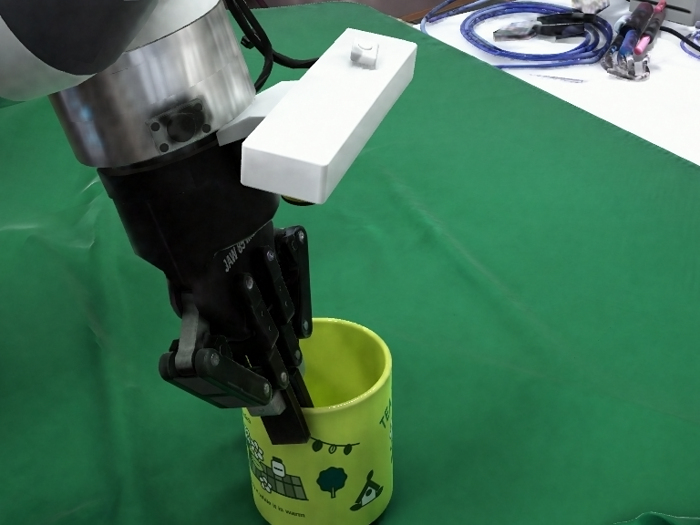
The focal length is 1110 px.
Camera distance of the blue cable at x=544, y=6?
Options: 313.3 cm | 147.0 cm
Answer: 147.0 cm
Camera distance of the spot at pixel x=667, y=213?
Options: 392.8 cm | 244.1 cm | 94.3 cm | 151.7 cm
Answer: 94.3 cm
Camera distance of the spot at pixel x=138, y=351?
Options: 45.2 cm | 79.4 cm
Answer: 79.4 cm
